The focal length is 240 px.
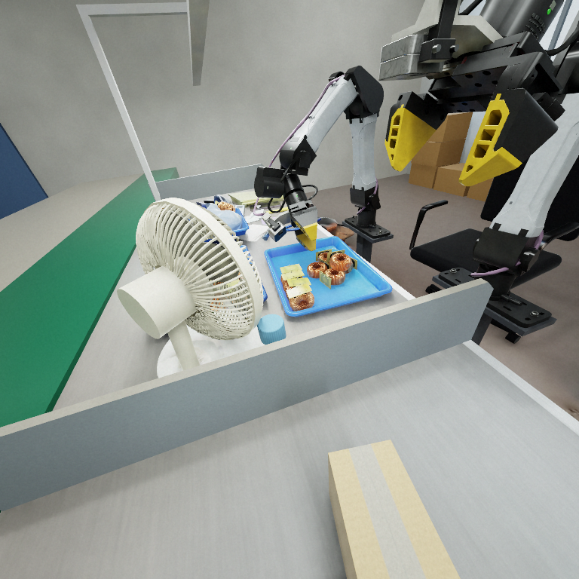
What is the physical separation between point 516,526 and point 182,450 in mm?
387

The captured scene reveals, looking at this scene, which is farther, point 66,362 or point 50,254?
point 50,254

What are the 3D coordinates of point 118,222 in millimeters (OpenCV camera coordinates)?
(-897, -354, 1268)

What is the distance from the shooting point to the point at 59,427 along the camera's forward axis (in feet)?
0.834

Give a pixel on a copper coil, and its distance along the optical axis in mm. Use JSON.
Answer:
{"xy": [305, 301], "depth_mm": 525}

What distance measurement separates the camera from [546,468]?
10.95 inches

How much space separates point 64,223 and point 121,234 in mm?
637

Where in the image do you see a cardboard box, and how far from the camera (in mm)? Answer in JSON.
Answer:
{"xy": [371, 488], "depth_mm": 192}

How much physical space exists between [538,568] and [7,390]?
77.3 centimetres

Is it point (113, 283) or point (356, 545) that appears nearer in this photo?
point (356, 545)

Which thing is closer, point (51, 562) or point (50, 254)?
point (51, 562)

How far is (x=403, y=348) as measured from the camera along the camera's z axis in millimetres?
381

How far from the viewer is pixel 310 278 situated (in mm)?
651

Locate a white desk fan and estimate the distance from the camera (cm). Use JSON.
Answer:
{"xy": [184, 322], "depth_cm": 35.9}

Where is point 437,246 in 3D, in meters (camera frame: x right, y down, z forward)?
(0.773, -0.226, 1.261)

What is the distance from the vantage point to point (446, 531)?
0.805ft

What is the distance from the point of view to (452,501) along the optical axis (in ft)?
0.864

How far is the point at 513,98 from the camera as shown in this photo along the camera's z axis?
7.06 inches

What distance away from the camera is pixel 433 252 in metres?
1.208

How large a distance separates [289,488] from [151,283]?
300mm
